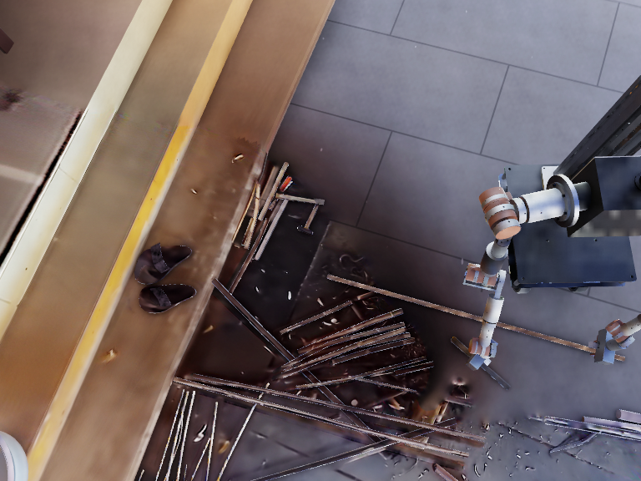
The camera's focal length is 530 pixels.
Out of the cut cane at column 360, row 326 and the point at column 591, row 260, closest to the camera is the point at column 591, row 260.
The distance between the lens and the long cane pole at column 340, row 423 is 8 feet.
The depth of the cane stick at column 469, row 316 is 8 feet.
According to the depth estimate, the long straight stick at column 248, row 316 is 8 feet from the camera.
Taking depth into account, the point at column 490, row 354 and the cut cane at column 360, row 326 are 2 feet apart.
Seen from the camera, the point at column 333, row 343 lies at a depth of 8 feet.
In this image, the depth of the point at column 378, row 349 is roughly 8 feet.
